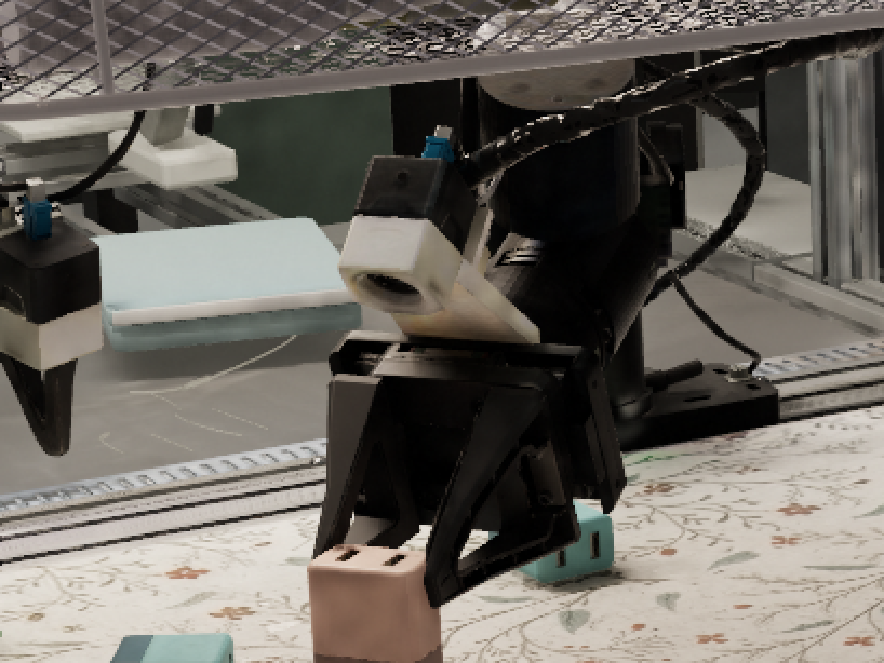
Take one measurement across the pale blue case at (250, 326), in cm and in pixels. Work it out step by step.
True span ≈ 14.7 cm
Edge pixels: (106, 332), (362, 323)
Apparent span = √((362 − 106)² + (332 − 323)²) = 256 px
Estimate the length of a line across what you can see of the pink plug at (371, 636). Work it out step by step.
True span ≈ 4.4 cm
Edge pixels: (311, 641), (440, 631)
Apparent span = √((440 − 311)² + (641 − 631)²) = 129 px
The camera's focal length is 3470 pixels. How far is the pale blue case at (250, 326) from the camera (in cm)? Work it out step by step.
Depth = focal length × true span ÷ apparent span = 3470 × 14.7 ÷ 256 = 199.3 cm
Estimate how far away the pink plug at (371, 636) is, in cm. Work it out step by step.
Depth = focal length × true span ÷ apparent span = 3470 × 4.4 ÷ 129 = 118.4 cm
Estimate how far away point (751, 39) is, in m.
0.88
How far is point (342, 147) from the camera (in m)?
2.56
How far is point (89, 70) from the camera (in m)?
0.81
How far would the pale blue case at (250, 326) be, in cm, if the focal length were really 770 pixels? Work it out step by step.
Depth = focal length × true span ÷ apparent span = 770 × 14.7 ÷ 256 = 44.2 cm
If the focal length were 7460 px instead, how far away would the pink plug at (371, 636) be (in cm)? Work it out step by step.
Depth = focal length × true span ÷ apparent span = 7460 × 4.4 ÷ 129 = 254.4 cm
